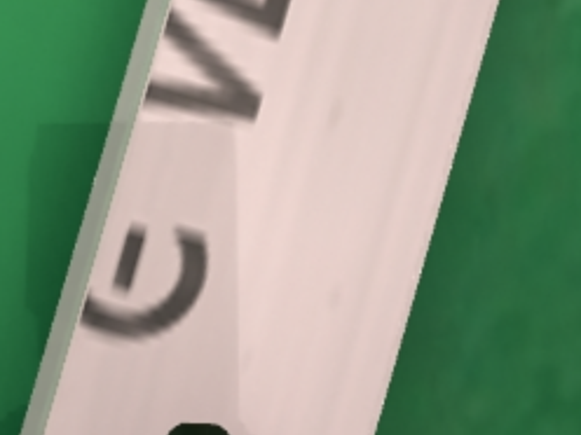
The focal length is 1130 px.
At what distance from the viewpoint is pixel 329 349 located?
0.432 feet

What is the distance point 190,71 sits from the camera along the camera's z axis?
0.128 metres

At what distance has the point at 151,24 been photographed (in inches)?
5.17

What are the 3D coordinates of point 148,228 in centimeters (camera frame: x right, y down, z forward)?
(-1.6, 0.1, 12.9)

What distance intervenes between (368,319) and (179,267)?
0.023 m

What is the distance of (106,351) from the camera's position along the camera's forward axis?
129 mm

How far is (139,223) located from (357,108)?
0.028 m

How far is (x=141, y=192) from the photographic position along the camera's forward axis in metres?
0.128

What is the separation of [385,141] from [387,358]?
0.025 meters

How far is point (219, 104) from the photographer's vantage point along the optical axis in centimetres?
12.9

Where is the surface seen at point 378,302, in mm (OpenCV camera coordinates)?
(10, 10, 132)

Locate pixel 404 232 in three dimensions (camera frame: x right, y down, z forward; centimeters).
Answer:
(1.3, 0.2, 13.2)

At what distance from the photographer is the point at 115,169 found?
13.1 cm

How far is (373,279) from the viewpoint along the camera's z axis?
13.2 cm

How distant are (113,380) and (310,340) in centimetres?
2.3

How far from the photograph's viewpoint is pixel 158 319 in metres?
0.129

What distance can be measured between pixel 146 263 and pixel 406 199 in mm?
31

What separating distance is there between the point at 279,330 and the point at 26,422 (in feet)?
0.104
